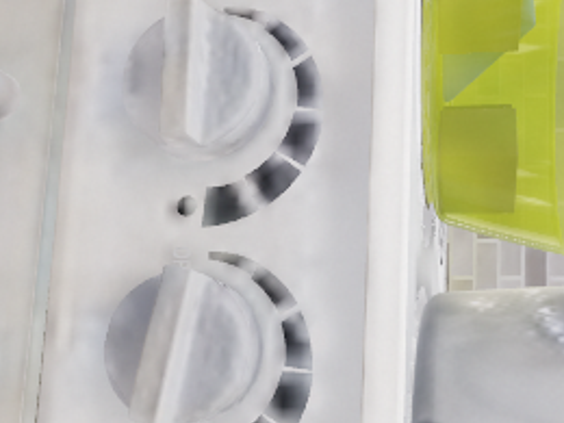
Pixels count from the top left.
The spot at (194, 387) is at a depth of 19.3 cm.
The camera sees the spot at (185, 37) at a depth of 20.2 cm.
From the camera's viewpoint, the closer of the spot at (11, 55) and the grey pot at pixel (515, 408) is the grey pot at pixel (515, 408).
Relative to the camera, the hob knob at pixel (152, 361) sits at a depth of 18.5 cm.
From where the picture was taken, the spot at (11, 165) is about 23.7 cm away.
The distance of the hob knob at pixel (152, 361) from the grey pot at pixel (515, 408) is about 9.0 cm.
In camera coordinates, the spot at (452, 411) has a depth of 19.1 cm.
